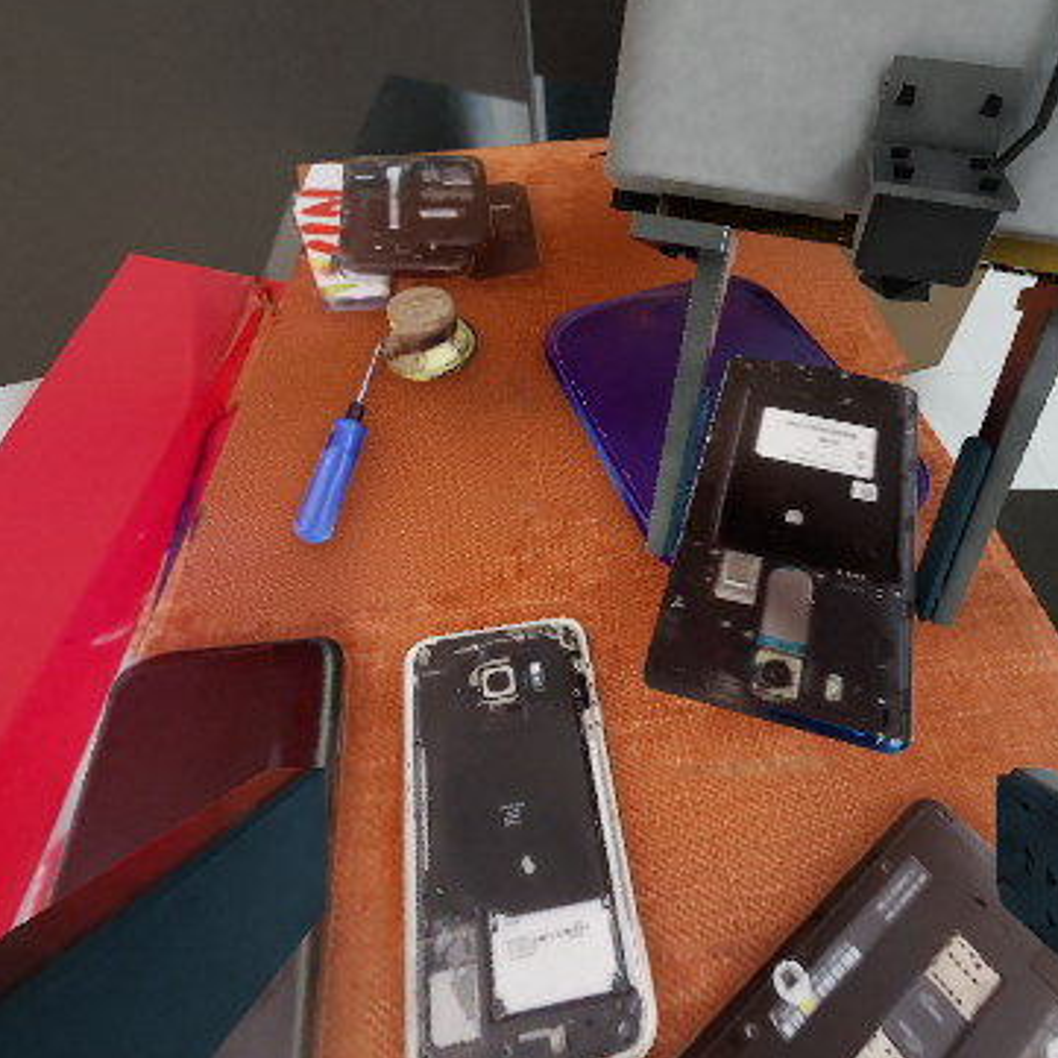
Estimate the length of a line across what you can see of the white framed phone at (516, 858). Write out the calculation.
Actual size ≈ 7.2 cm
Edges: (402, 879), (626, 838)
Apparent size = √((626 − 402)² + (879 − 838)²) = 228 px
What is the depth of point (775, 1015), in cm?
18.9
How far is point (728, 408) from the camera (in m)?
0.260
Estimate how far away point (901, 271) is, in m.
0.139
